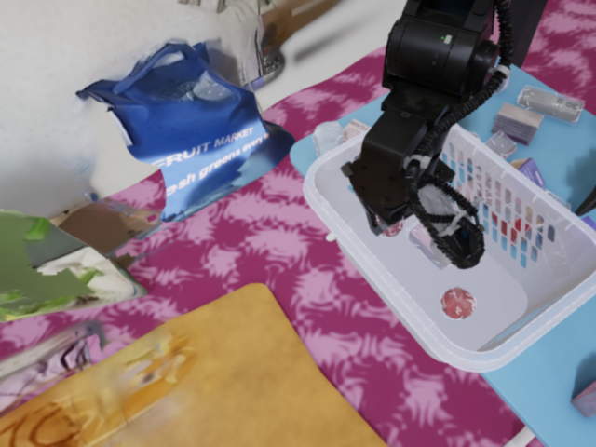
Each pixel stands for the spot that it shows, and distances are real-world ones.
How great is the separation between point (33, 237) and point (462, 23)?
65.2 centimetres

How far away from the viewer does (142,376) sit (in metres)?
0.741

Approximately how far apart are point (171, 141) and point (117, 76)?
0.152 m

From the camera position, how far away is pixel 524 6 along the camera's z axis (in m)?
0.745

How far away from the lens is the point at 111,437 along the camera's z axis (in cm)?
69.6

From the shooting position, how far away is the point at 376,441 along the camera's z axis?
25.98 inches

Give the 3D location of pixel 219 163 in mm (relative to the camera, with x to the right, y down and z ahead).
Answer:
(-166, -127, 911)

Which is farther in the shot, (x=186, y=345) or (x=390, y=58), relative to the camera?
(x=186, y=345)

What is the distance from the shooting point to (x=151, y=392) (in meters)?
0.725

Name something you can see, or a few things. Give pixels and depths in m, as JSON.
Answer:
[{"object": "white plastic basket", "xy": [575, 283], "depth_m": 0.421}, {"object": "blue shopping bag", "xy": [184, 103], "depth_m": 0.827}, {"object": "green bag", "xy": [52, 272], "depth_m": 0.668}, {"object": "wrapped grey packet", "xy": [539, 99], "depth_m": 0.664}, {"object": "red ball", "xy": [451, 306], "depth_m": 0.487}]

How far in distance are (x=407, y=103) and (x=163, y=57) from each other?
61.6cm

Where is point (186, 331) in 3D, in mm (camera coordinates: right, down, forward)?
(-203, 196, 787)

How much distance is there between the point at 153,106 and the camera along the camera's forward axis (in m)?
0.806

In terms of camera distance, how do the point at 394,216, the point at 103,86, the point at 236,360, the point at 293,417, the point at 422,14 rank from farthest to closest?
the point at 103,86, the point at 236,360, the point at 293,417, the point at 394,216, the point at 422,14

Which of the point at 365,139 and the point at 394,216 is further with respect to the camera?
the point at 394,216

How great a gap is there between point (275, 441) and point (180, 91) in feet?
2.118

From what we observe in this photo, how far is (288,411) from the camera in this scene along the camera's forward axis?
27.44 inches

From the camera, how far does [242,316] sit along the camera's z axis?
0.792m
